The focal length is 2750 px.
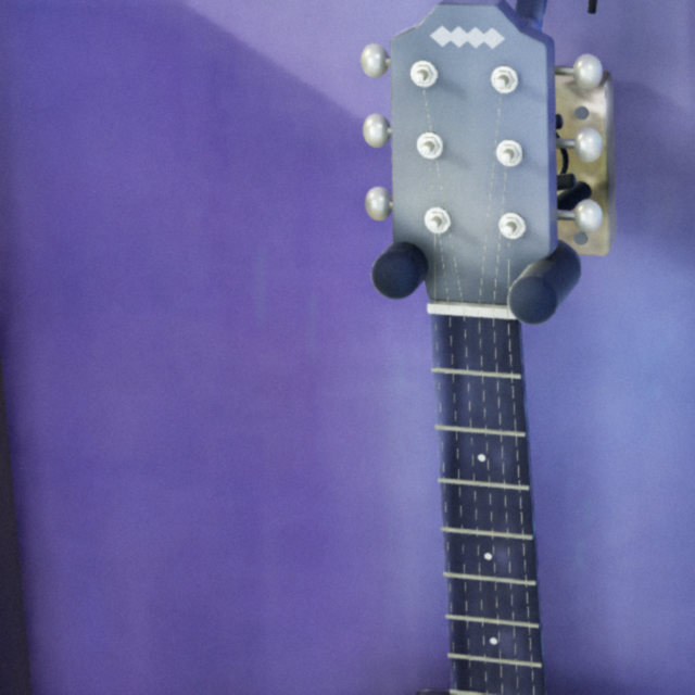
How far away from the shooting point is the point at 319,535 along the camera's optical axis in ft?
5.327

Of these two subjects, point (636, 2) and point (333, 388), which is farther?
point (333, 388)

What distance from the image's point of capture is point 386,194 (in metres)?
1.331

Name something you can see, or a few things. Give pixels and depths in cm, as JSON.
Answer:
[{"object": "acoustic guitar", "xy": [468, 179], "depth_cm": 129.6}]

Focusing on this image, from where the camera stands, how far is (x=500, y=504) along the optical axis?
4.475 feet

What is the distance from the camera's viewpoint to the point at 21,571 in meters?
1.707

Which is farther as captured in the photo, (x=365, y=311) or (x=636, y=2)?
(x=365, y=311)

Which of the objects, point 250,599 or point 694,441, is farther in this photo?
point 250,599

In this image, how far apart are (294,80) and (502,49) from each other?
0.225 meters

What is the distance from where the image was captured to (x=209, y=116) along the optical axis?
59.04 inches

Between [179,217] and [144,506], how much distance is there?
0.671 feet

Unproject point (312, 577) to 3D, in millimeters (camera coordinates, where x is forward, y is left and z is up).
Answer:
(1641, 21, -137)

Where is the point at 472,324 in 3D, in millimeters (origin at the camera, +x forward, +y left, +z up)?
(1320, -60, 11)

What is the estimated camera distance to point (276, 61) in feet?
4.822

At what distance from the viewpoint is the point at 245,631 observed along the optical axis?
1678mm

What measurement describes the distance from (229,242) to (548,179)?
0.301m

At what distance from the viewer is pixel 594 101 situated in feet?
4.582

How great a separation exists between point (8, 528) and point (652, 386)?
407 mm
